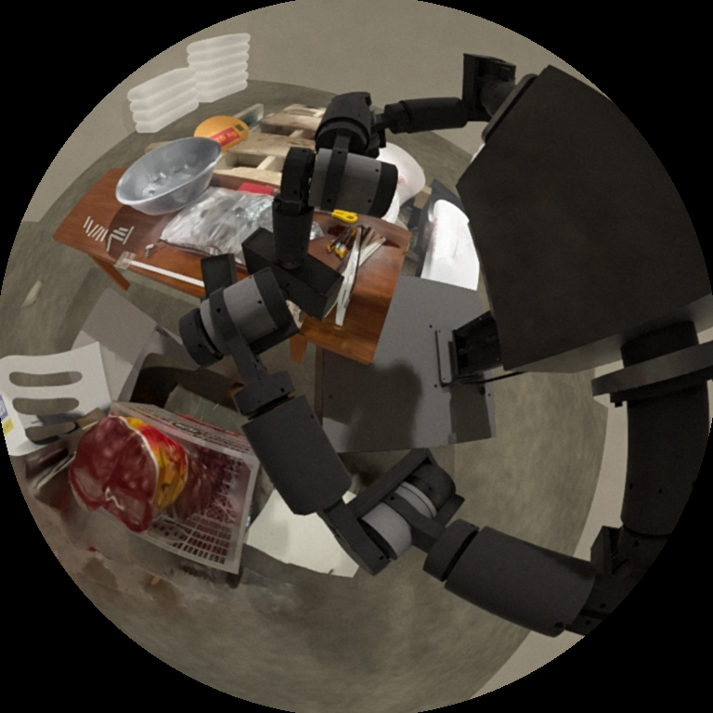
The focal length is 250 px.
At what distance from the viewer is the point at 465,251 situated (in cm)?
97.3

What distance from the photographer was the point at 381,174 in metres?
0.17

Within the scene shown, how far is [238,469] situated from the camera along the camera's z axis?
2.138 feet

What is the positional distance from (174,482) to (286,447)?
449 mm

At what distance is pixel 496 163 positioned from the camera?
0.673 feet

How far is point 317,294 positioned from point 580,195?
32.1 centimetres

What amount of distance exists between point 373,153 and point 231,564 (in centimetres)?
92.7

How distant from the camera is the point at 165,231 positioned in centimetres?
45.0

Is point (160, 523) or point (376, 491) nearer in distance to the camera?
point (376, 491)

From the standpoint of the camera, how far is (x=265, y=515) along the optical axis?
53.6cm

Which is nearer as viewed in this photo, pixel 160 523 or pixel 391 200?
pixel 391 200

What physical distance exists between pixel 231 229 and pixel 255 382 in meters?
0.45

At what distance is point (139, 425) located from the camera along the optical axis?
37.8 centimetres

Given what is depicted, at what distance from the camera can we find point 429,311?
0.77m

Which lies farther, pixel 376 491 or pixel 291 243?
pixel 291 243

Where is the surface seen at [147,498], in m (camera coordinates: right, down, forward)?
(-0.436, 0.295, 0.328)

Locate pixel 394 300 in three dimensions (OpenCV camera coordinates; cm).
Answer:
(11.5, -17.2, 74.3)

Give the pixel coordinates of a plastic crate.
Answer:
(178, 428)

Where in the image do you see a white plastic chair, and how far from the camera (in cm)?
(106, 370), 54.1 cm
